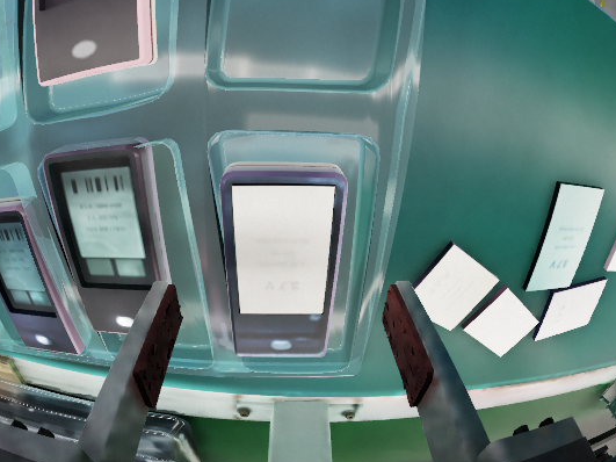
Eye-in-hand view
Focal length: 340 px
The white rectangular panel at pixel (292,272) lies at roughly 15.4 cm from the camera.
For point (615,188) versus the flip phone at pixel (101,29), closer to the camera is the flip phone at pixel (101,29).
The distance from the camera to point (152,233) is 14.0 cm.
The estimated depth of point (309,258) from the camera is 15.1 cm.
